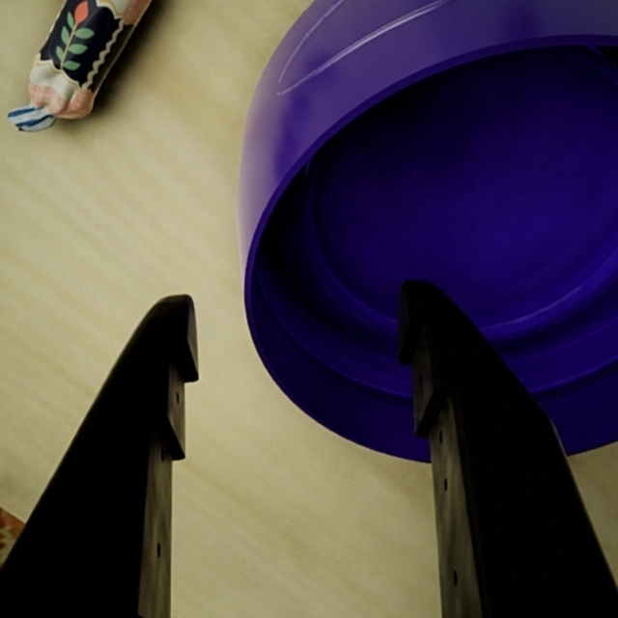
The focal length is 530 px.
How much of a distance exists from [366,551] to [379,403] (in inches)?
3.30

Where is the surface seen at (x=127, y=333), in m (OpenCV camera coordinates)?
(-0.052, 0.007, 0.153)

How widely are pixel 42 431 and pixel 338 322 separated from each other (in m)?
0.10

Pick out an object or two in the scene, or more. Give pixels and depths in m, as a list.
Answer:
- candy (96, 27): 0.108 m

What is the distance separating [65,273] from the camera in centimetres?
14.7

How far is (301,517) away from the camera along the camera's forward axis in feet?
0.57

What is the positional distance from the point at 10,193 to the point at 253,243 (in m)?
0.10

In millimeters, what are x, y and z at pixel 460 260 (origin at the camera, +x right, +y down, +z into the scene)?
(34, -11, 122)

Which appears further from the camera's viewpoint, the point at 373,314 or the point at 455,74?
the point at 373,314

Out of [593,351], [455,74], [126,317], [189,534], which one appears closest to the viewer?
[455,74]

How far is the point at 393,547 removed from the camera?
0.17 m

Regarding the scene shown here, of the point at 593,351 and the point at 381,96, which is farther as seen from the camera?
the point at 593,351

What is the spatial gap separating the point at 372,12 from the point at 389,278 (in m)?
0.07

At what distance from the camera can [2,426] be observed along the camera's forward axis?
0.17 m

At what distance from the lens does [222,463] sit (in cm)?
16.8

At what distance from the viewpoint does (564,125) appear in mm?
101

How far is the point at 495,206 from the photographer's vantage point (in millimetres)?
112

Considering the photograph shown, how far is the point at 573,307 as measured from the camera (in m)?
0.12
